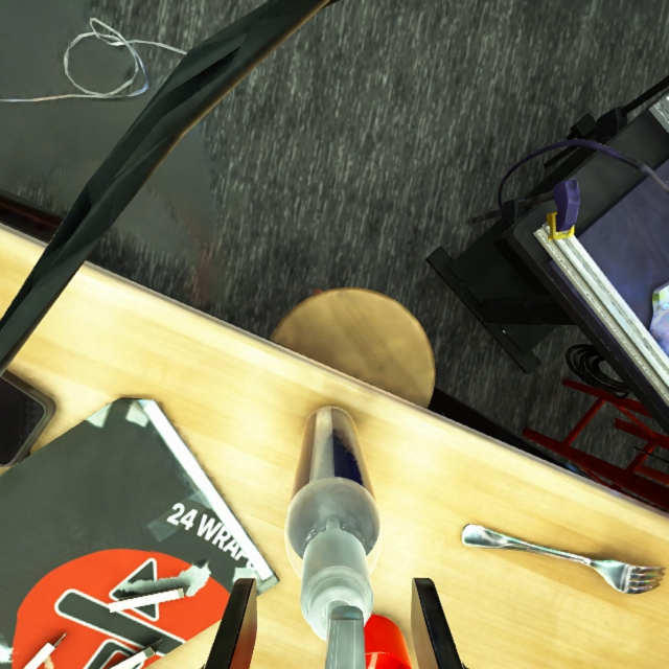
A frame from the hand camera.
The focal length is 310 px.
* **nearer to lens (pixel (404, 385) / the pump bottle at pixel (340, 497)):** The pump bottle at pixel (340, 497)
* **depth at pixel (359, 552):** 12.3 centimetres
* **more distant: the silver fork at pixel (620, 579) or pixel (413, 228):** Pixel (413, 228)
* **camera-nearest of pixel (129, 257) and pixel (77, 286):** Pixel (77, 286)
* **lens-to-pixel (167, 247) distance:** 123.8 centimetres
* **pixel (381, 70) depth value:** 123.0 centimetres
